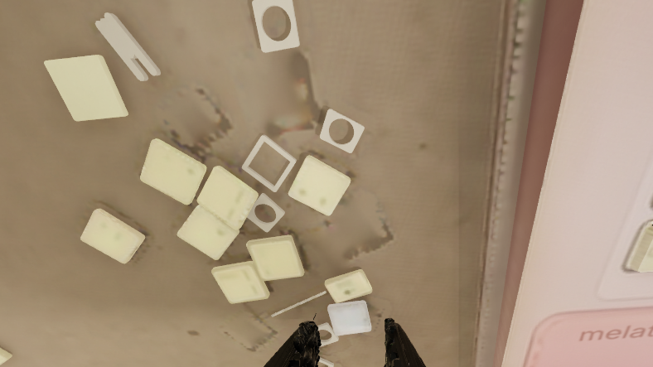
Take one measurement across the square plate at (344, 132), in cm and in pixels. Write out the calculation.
Physical span ≈ 1.0 cm
Endpoints: (324, 122), (358, 140)
Span in pixels = sqrt((358 - 324)^2 + (140 - 122)^2) = 38 px
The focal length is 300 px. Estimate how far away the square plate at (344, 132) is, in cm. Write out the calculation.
Depth = focal length * physical span / span in pixels = 300 * 1.0 / 38 = 7.9 cm
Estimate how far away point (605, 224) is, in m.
0.074
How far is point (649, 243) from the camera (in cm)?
7.5
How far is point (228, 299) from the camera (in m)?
0.107
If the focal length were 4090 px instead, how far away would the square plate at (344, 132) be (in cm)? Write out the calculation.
Depth = focal length * physical span / span in pixels = 4090 * 1.0 / 38 = 107.6 cm
